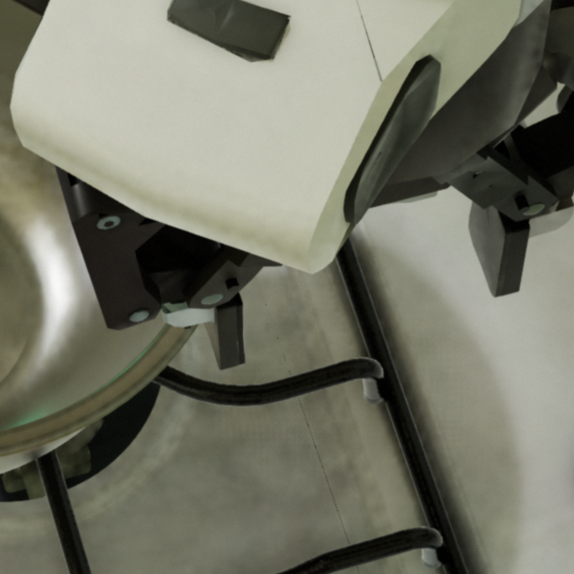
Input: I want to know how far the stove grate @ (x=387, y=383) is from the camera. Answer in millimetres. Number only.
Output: 808
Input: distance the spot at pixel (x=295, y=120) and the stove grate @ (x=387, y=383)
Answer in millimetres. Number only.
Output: 371
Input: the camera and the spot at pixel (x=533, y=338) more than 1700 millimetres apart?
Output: no
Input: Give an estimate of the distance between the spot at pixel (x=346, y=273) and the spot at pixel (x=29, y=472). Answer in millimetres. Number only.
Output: 121
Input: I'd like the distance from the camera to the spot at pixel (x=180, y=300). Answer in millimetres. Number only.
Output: 618
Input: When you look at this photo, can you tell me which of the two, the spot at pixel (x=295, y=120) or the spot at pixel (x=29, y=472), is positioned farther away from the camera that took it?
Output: spot at pixel (x=29, y=472)
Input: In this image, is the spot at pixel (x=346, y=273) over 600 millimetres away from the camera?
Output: yes
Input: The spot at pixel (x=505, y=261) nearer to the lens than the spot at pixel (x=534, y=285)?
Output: yes
